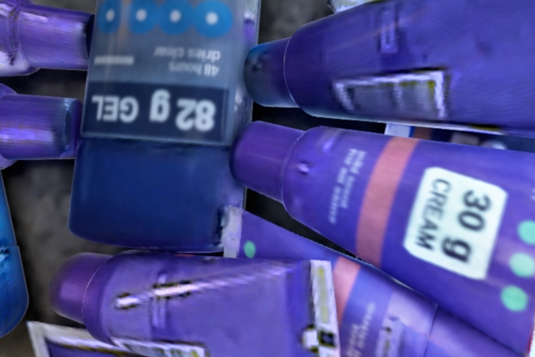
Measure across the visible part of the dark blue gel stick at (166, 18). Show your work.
Real size ≈ 5.7 cm
Edges: (95, 13), (259, 25)
Apparent size = √((259 − 95)² + (25 − 13)²) = 164 px
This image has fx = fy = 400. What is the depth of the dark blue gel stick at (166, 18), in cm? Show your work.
Distance from the camera = focal length × real size ÷ apparent size = 400 × 5.7 ÷ 164 = 13.9 cm
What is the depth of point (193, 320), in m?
0.112
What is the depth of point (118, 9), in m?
0.137
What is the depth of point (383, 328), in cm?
10.0
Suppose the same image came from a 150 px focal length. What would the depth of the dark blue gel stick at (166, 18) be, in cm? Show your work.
Distance from the camera = focal length × real size ÷ apparent size = 150 × 5.7 ÷ 164 = 5.2 cm
